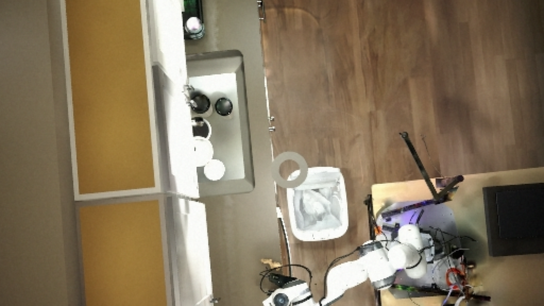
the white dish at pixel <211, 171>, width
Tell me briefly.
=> Just about 0.11 meters.
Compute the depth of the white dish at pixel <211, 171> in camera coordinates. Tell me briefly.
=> About 4.23 meters from the camera.
